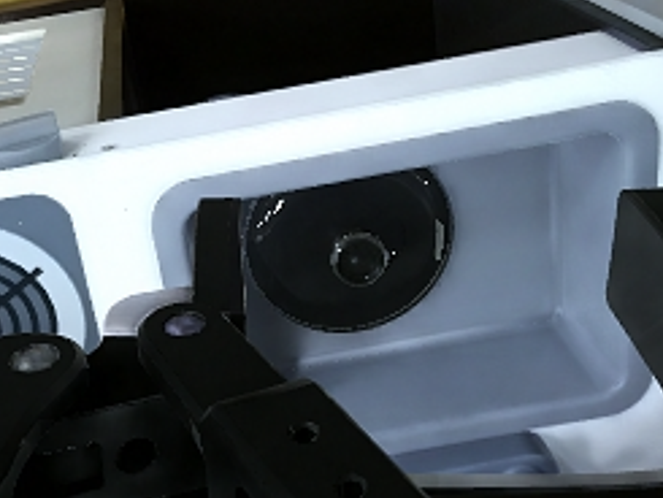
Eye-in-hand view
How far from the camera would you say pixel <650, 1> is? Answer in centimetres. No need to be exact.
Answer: 58 cm
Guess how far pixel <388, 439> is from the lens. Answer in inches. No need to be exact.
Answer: 22 in
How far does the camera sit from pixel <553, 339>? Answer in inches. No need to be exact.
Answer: 25 in
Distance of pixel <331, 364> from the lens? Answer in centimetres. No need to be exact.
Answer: 62 cm
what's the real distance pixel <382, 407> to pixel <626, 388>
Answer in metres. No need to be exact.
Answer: 0.13 m
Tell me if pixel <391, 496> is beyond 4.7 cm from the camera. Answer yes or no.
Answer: Yes
